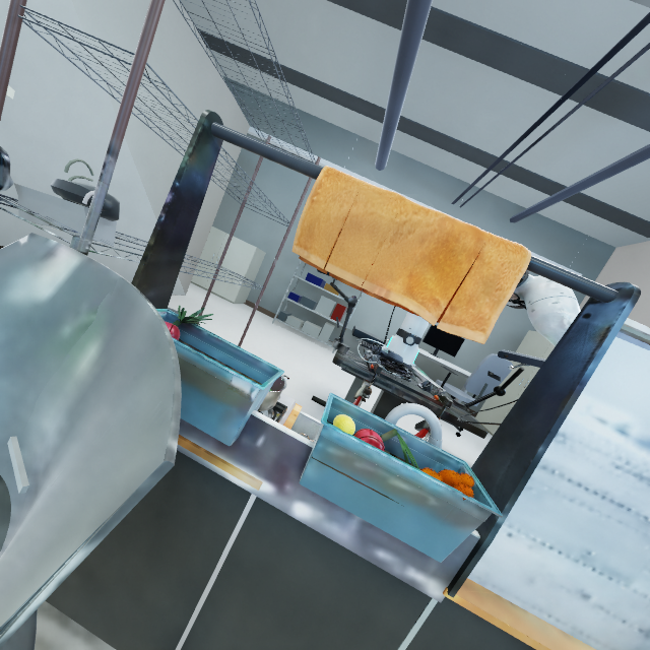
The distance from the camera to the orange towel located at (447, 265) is 33 centimetres.
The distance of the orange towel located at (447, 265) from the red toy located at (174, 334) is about 46 centimetres.
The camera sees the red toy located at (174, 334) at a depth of 38 centimetres.
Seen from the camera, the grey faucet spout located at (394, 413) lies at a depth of 40 centimetres.
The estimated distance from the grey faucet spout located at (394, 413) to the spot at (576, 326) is 31 centimetres.
